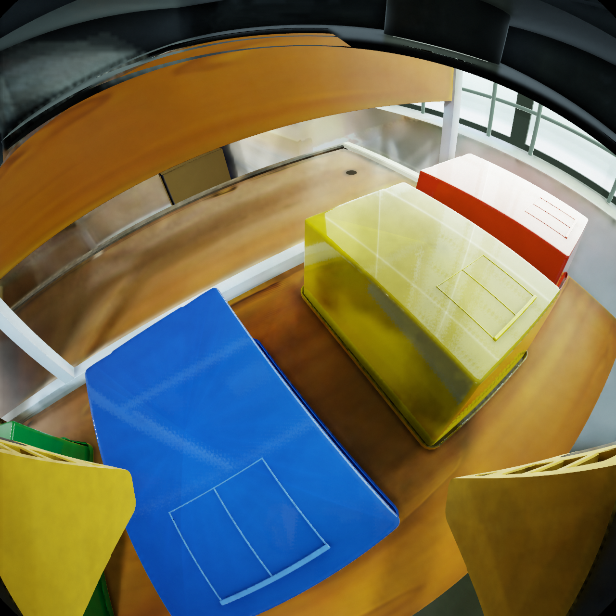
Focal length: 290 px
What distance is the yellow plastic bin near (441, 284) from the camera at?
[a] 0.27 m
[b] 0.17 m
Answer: [a]
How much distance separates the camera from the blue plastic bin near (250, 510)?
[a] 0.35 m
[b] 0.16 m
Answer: [b]
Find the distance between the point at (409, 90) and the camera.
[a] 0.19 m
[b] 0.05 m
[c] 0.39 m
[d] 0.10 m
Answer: [c]
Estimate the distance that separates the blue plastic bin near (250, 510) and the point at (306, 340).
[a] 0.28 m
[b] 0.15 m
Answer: [a]
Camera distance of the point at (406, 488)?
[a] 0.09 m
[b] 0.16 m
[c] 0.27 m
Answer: [c]
